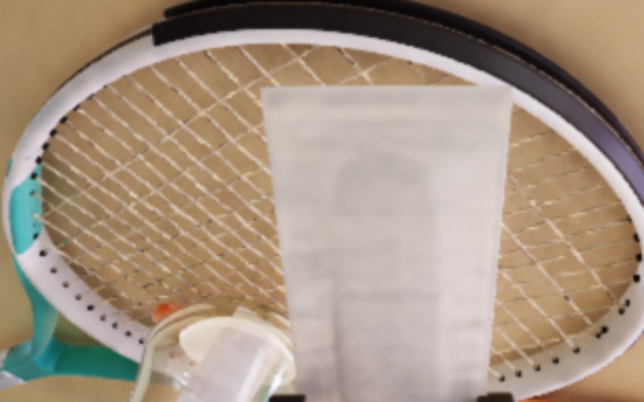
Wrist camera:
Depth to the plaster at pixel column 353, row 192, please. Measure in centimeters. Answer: 9.8 centimeters
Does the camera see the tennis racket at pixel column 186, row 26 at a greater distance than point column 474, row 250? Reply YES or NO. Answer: YES
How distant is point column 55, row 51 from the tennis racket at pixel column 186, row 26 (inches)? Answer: 3.4 inches
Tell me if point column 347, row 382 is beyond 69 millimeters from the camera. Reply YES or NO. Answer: YES
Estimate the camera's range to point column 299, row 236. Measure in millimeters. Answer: 104 millimeters
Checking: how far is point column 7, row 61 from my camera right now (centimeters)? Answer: 28.4 centimeters
